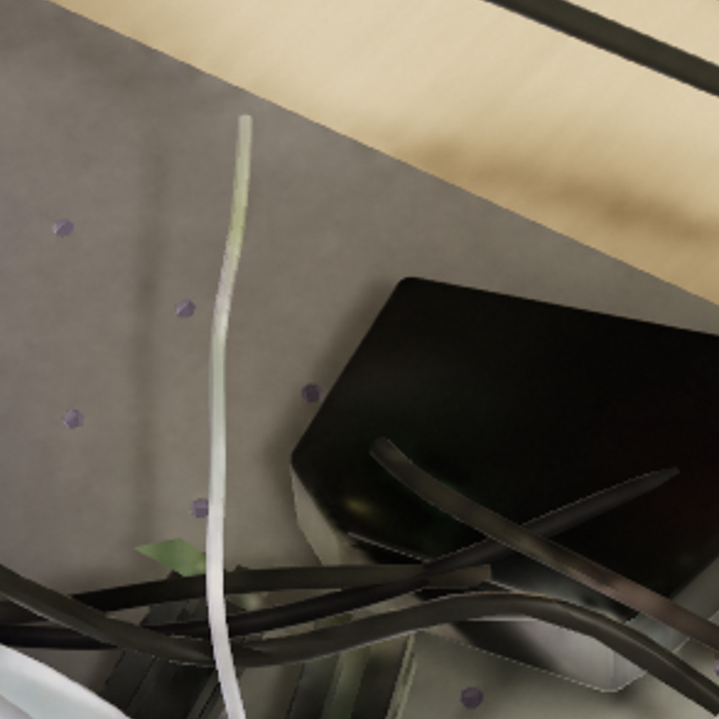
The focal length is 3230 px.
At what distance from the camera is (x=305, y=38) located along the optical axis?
32.98 inches

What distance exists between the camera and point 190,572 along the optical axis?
704 millimetres

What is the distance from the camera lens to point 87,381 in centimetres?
76.6

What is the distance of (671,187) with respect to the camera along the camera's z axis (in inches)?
31.63

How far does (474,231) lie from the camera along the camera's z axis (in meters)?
0.785

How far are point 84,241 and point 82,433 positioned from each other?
0.056m

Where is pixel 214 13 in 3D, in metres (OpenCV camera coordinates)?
(-0.038, -0.090, 0.844)

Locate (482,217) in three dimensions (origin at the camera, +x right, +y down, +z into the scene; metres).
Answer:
(0.030, -0.035, 0.788)

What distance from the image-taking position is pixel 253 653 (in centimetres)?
64.9

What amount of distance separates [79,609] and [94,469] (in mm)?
118

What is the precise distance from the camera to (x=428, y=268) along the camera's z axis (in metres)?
0.780

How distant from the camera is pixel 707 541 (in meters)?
0.694

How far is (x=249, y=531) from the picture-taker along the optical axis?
0.740 metres

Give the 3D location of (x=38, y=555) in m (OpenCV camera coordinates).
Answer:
(-0.073, 0.045, 0.740)
